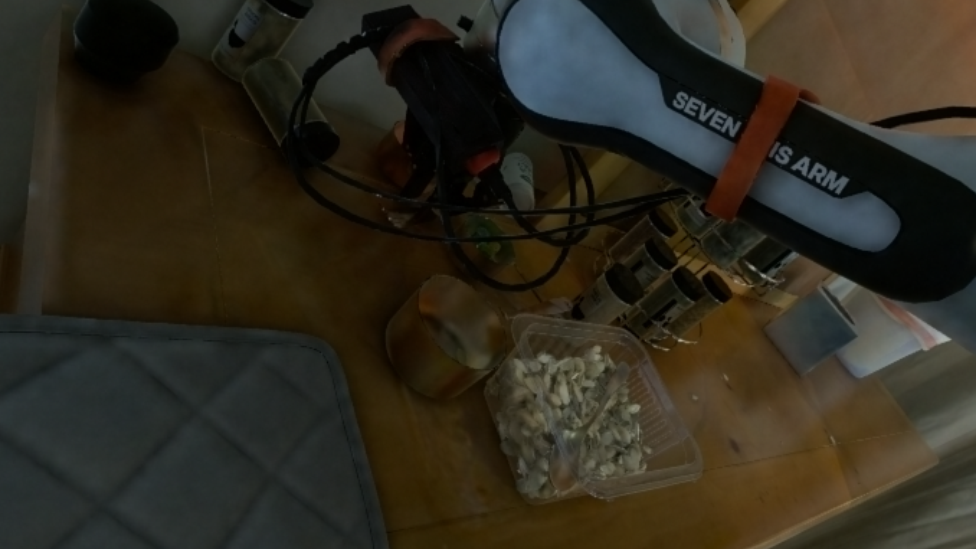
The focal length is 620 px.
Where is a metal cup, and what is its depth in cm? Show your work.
Pixel: (435, 324)
Opposite edges: (404, 380), (484, 299)
Size in pixels = sqrt((484 - 404)^2 + (380 - 299)^2) = 114 px
Physical size ≈ 9.1 cm
Depth = focal length * physical size / size in pixels = 620 * 9.1 / 114 = 49.5 cm
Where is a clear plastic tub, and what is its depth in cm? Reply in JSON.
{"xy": [664, 415], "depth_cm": 55.7}
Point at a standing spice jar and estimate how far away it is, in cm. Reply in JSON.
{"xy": [231, 55], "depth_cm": 52.1}
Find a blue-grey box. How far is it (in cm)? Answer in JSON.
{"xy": [808, 345], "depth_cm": 114.0}
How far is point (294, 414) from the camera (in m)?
0.35
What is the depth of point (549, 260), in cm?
73.5
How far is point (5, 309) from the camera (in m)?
0.53
